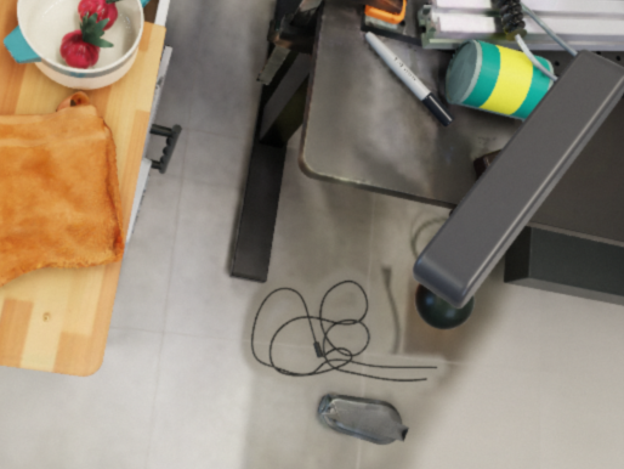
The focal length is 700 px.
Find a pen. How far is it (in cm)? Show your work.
Position in the image: (440, 108)
Edges: (367, 32), (450, 122)
Span in pixels = √((450 - 367)² + (122 - 32)²) = 122 px
Real span ≈ 12.0 cm
Depth = focal length · real span / span in pixels = 700 · 12.0 / 122 = 68.9 cm
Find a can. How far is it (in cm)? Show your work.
Position in the image: (500, 80)
Edges: (491, 112), (507, 47)
Span in pixels = √((507 - 491)² + (112 - 47)²) = 67 px
Real span ≈ 6.2 cm
Depth = focal length · real span / span in pixels = 700 · 6.2 / 67 = 64.8 cm
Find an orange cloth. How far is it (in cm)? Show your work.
Position in the image: (12, 225)
Edges: (9, 115), (38, 268)
Span in pixels = √((38 - 9)² + (268 - 115)²) = 156 px
Real span ≈ 16.1 cm
Depth = focal length · real span / span in pixels = 700 · 16.1 / 156 = 72.2 cm
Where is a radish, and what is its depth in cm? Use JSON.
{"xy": [83, 52], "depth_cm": 72.5}
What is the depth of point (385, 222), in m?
1.457
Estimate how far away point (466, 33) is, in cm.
67.0
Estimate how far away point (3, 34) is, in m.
0.748
